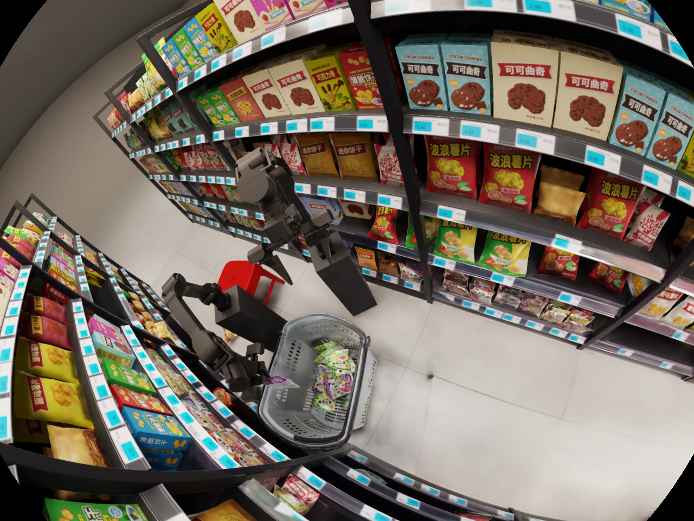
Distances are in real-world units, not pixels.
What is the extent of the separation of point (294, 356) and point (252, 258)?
2.303ft

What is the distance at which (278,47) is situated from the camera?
814 mm

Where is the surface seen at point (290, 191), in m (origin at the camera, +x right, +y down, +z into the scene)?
(-0.167, -0.206, 0.787)

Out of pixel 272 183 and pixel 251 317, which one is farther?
pixel 251 317

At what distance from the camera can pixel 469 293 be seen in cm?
107.8

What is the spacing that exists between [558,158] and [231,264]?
165.7cm

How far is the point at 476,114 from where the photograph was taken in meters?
0.457

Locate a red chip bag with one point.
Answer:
(383, 230)

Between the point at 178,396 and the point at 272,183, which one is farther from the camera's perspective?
the point at 178,396

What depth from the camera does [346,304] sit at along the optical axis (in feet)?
4.238

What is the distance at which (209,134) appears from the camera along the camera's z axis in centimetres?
91.2

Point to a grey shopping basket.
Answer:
(357, 401)

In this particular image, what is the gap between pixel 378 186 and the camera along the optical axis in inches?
32.42

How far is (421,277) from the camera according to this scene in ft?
3.847

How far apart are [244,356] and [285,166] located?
0.550 m

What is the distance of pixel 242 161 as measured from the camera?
49.1 cm

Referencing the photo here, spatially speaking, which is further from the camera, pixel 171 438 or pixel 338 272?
pixel 338 272

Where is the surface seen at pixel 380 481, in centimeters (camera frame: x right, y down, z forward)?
(12.5, 81.1, 77.3)

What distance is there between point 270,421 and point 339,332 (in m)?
0.465
